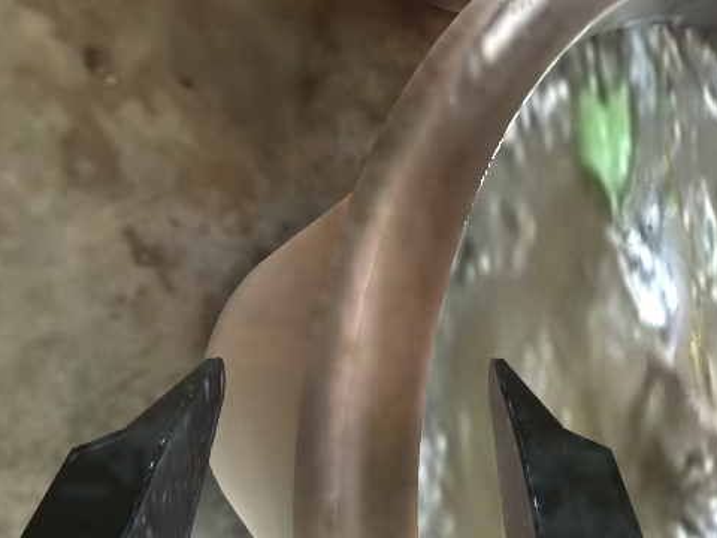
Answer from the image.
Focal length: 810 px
How far is pixel column 595, row 214 from where the picture was taken in centimeters? Number only. Answer: 19
What's the range from the camera to pixel column 675, row 24 in centimeters? Number only. Answer: 21
Please report the distance between the lens and pixel column 254, row 344. Give it in centimeters. Number only. Answer: 26
Which is nearer in depth, pixel column 608, row 8 or pixel column 69, row 502? Answer: pixel column 69, row 502
What distance is there between pixel column 608, row 8 and pixel column 595, row 214 in centimeters? Number only. Answer: 5
What depth does the camera see pixel column 312, row 505 at in centimeters? Number only. Answer: 12
7 cm: is pixel column 557, row 475 farther than that from the camera? Answer: yes
